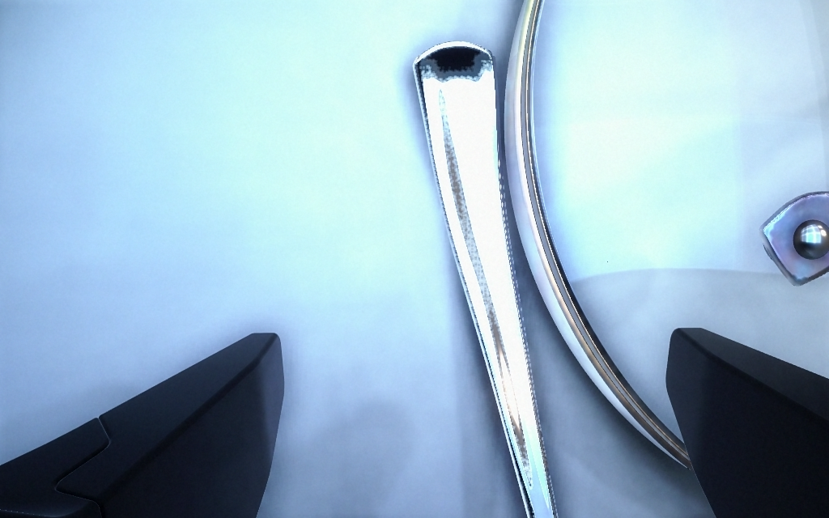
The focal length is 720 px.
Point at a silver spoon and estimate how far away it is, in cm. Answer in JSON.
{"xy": [441, 79], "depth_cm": 14.1}
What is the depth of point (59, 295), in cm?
12.7
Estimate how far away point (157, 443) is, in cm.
7.0
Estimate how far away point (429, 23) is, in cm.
14.6
